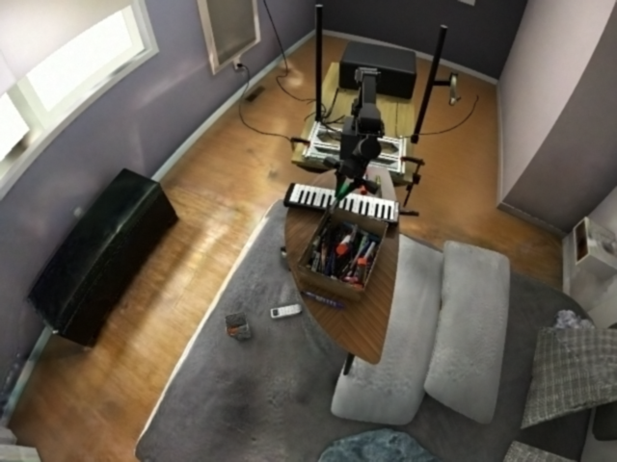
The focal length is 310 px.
Checking: how far is the black pen holder at <239, 337> from my camera right now, in centimetres? Roughly is fine.

around 132 cm

What's the depth of the spot at <292, 355> in this frame, in centimetres? Roughly is fine.

around 126 cm

Is the brown cardboard box at <329, 285> farther from the camera than the bench at <61, 302>, or is it the other way around?

the bench

Looking at this photo, what's the depth of the checkered pillow at <584, 375>, in centimetres? Roughly is fine.

around 79 cm

